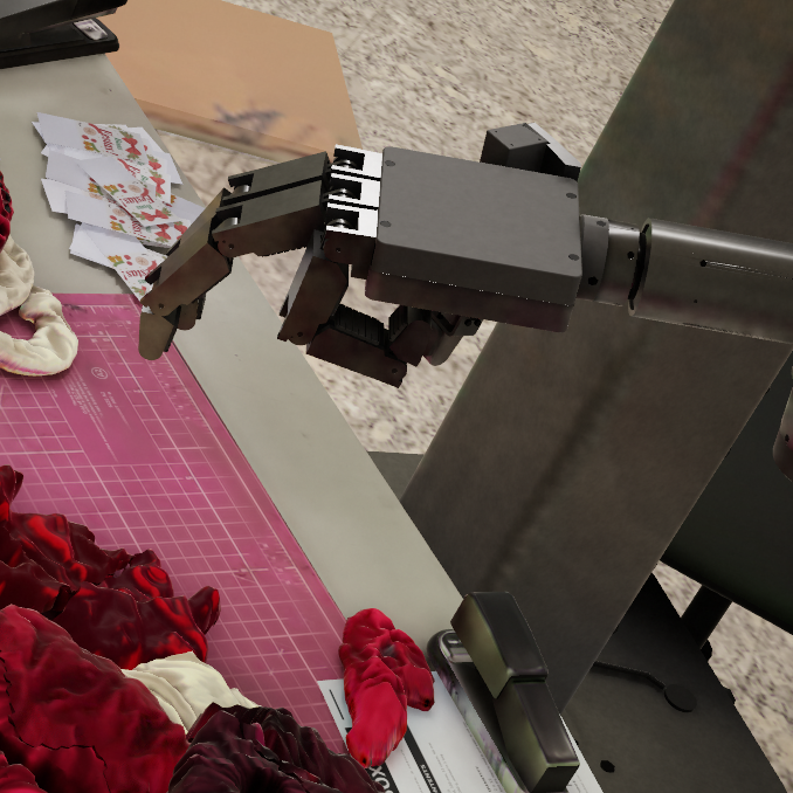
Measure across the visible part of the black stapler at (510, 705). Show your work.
Actual size ≈ 5.0 cm
Opposite edges: (468, 727), (548, 687)
Size in the image = √((548 - 468)² + (727 - 687)²) = 89 px
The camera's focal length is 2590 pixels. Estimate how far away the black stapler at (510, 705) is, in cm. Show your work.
Depth = focal length × actual size / size in the image = 2590 × 5.0 / 89 = 145.5 cm
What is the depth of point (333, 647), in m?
1.439
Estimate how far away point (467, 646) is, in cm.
144.2
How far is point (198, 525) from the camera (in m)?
1.474
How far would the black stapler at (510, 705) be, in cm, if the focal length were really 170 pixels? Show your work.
Depth = focal length × actual size / size in the image = 170 × 5.0 / 89 = 9.6 cm
